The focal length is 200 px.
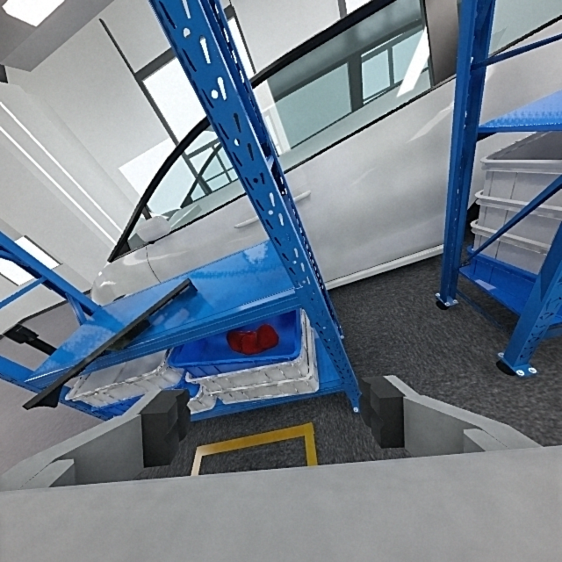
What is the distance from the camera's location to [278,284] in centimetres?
57.5

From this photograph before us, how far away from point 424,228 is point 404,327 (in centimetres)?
62.8

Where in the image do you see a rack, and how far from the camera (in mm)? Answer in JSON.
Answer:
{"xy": [231, 292], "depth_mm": 644}

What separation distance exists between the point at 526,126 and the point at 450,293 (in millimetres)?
792

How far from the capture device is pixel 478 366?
894mm

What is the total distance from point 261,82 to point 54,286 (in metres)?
1.49

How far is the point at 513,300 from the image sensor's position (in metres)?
0.76

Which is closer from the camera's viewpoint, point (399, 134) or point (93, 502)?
point (93, 502)

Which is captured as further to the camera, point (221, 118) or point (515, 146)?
point (515, 146)

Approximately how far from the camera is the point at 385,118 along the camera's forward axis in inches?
41.46

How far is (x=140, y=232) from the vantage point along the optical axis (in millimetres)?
1333

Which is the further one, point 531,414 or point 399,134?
point 399,134

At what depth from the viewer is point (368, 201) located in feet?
3.84

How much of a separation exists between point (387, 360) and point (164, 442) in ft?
4.02

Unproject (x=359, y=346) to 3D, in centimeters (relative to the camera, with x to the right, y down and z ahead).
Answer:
(46.7, 38.9, 118.4)

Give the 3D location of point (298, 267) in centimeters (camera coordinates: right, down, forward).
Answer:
(4.0, -3.2, 47.0)

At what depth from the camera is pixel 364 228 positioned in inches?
49.15

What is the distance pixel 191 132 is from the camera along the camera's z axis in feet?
3.84
